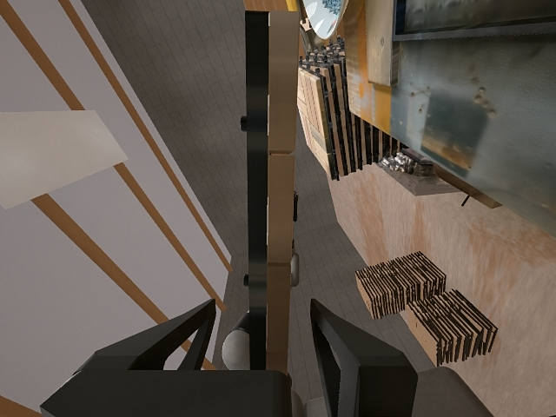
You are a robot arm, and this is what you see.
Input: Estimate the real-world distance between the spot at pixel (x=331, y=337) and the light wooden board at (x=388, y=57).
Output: ~341 mm.
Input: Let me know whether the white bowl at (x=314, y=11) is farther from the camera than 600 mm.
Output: No.
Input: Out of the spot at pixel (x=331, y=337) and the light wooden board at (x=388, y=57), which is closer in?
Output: The spot at pixel (x=331, y=337).
